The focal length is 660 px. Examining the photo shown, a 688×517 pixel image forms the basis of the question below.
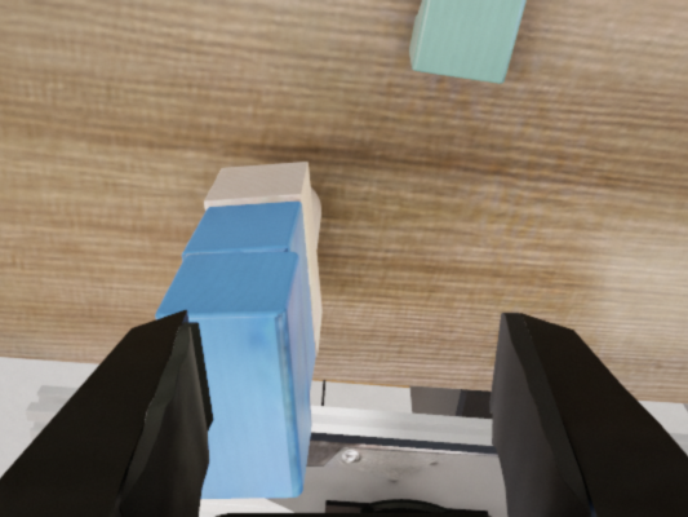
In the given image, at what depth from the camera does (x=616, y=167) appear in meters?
0.253

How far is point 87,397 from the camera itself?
0.305ft

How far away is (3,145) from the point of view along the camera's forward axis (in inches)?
10.06

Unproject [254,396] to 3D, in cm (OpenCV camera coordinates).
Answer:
(-2.1, 3.3, 15.9)

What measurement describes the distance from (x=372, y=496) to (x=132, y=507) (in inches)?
11.15

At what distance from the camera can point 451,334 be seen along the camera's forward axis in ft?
0.965

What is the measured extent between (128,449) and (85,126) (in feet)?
0.643

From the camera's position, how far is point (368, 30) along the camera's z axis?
0.231 m

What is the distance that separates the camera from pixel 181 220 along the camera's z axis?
0.269 metres

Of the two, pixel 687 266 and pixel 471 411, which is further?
pixel 471 411

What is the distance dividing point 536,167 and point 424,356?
0.328 ft

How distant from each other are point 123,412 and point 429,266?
199 mm

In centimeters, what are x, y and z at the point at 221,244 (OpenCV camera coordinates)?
(-3.3, -0.4, 17.6)

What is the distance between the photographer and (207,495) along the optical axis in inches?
6.93

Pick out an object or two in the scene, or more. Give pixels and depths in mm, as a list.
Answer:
- natural wood rectangular block (273, 190): 201 mm

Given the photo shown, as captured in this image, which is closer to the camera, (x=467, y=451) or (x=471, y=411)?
(x=467, y=451)

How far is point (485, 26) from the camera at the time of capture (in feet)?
0.657

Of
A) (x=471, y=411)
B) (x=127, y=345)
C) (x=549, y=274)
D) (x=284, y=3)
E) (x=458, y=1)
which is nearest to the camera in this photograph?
(x=127, y=345)
